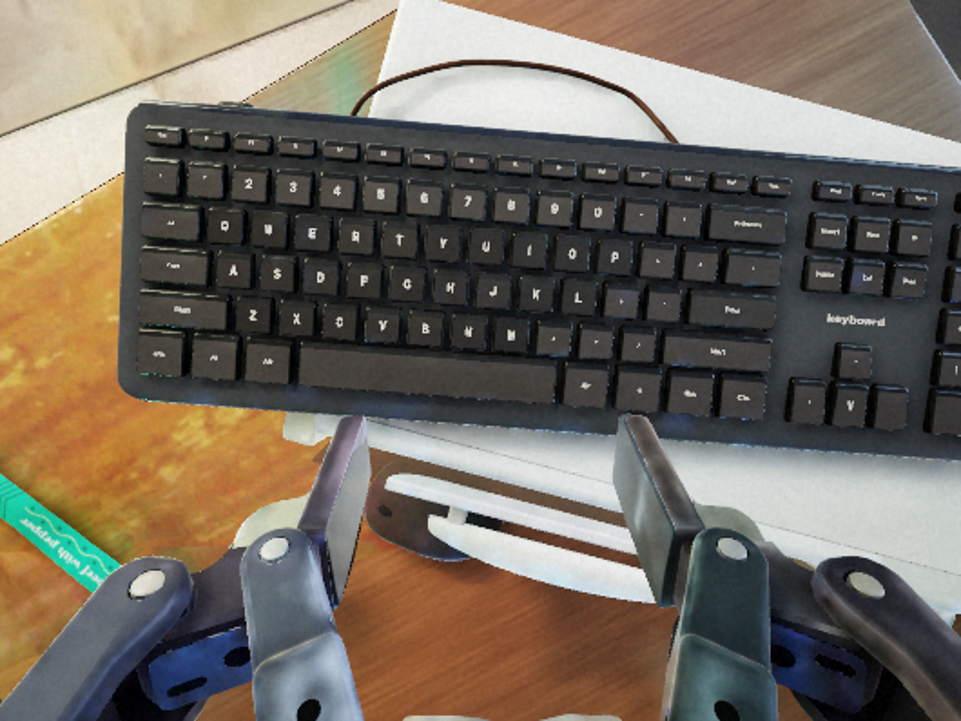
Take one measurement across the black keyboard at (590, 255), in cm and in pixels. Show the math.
True span ≈ 13.5 cm
Edges: (577, 432), (599, 135)
Span in the image = √((599 − 577)² + (432 − 135)²) = 298 px
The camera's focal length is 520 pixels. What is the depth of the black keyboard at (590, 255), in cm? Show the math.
Distance = focal length × true span / span in the image = 520 × 13.5 / 298 = 23.6 cm
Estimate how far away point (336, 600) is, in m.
0.103
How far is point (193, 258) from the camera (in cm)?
22.9
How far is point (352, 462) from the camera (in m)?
0.117
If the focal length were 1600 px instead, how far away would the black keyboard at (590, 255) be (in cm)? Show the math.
Distance = focal length × true span / span in the image = 1600 × 13.5 / 298 = 72.5 cm
